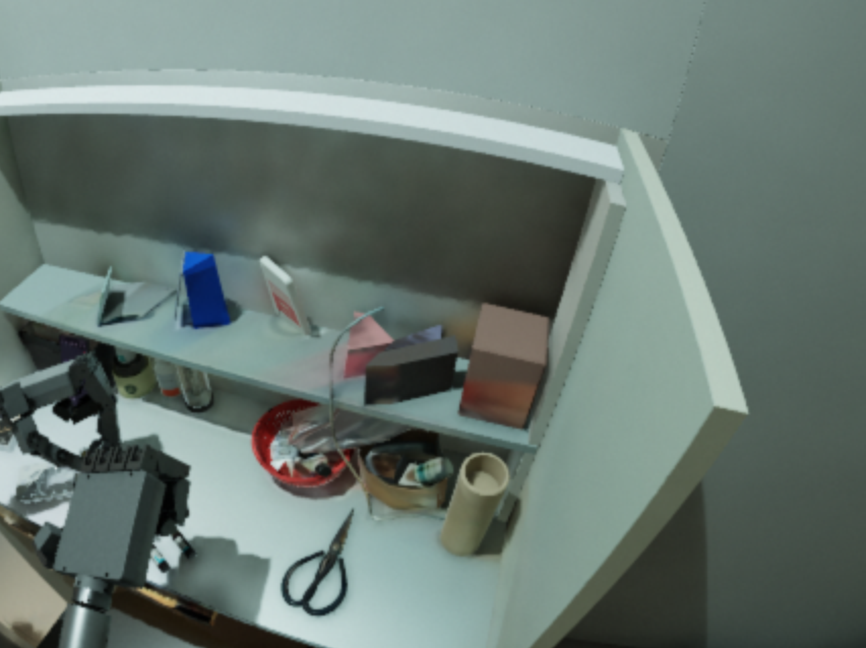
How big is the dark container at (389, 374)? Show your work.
Actual size ≈ 12.6 cm
Edge pixels: (365, 382), (455, 362)
Size in pixels = sqrt((455 - 365)^2 + (382 - 362)^2) = 92 px
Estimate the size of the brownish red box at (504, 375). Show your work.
Actual size ≈ 15.8 cm
Edge pixels: (494, 424), (519, 311)
Size in pixels = sqrt((519 - 494)^2 + (424 - 311)^2) = 116 px
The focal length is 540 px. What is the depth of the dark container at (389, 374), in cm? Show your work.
Depth = focal length * actual size / size in pixels = 540 * 12.6 / 92 = 74.0 cm
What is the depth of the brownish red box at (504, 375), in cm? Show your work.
Depth = focal length * actual size / size in pixels = 540 * 15.8 / 116 = 73.6 cm
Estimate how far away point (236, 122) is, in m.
0.667
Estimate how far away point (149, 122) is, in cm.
69.1
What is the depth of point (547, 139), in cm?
55.4
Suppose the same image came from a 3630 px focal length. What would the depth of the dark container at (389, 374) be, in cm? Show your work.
Depth = focal length * actual size / size in pixels = 3630 * 12.6 / 92 = 497.2 cm
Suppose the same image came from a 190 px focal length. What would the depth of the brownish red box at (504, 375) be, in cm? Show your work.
Depth = focal length * actual size / size in pixels = 190 * 15.8 / 116 = 25.9 cm
